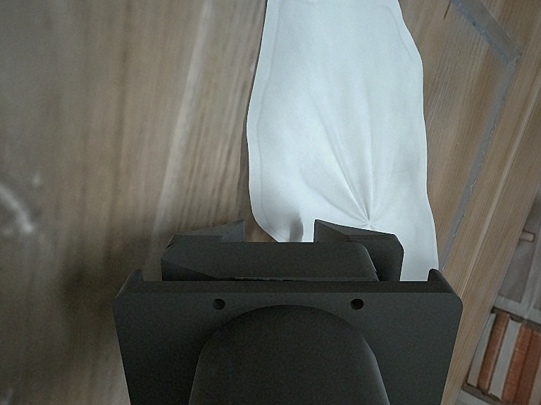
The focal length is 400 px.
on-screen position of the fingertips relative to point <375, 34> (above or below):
Below.
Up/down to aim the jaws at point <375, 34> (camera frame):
Up.
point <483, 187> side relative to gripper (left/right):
Right.
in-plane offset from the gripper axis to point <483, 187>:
Right by 9.4in; down by 2.5in.
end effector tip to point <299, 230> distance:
0.6in.
